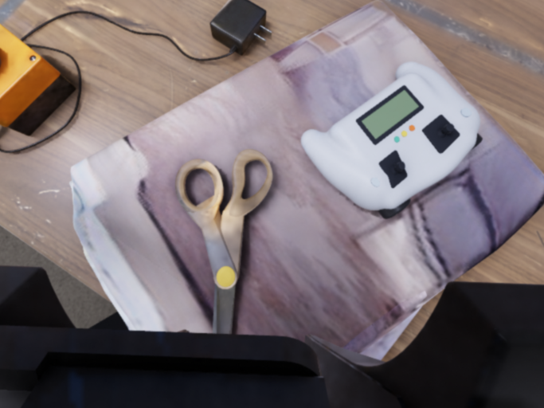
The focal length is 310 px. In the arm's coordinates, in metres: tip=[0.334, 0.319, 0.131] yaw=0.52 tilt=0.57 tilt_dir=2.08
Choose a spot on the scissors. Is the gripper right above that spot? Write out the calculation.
Scissors: at (216, 228)
Spot straight below the gripper: (248, 287)
Error right in the picture ≈ -0.030 m
Error up in the picture ≈ 0.051 m
Picture right, in the arm's axes = (cos(yaw), sin(yaw)) = (cos(0.52), sin(0.52)) = (0.868, 0.497)
Picture up, in the arm's axes = (-sin(yaw), cos(yaw)) = (-0.497, 0.868)
Move = error right × picture right + error up × picture up = -0.030 × (0.868, 0.497) + 0.051 × (-0.497, 0.868) = (-0.051, 0.029) m
Goal = tip + move = (0.334, 0.319) + (-0.051, 0.029) = (0.283, 0.348) m
Distance to move = √((-0.051)² + 0.029²) = 0.059 m
Lined up (within 0.02 m)? 0.059 ≥ 0.02, so no
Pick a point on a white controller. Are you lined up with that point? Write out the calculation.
White controller: at (424, 139)
Spot straight below the gripper: (248, 287)
Error right in the picture ≈ 0.147 m
Error up in the picture ≈ 0.131 m
Picture right, in the arm's axes = (cos(yaw), sin(yaw)) = (cos(0.52), sin(0.52)) = (0.868, 0.497)
Picture up, in the arm's axes = (-sin(yaw), cos(yaw)) = (-0.497, 0.868)
Move = error right × picture right + error up × picture up = 0.147 × (0.868, 0.497) + 0.131 × (-0.497, 0.868) = (0.062, 0.187) m
Goal = tip + move = (0.334, 0.319) + (0.062, 0.187) = (0.396, 0.506) m
Distance to move = √(0.062² + 0.187²) = 0.197 m
Lined up (within 0.02 m)? 0.197 ≥ 0.02, so no
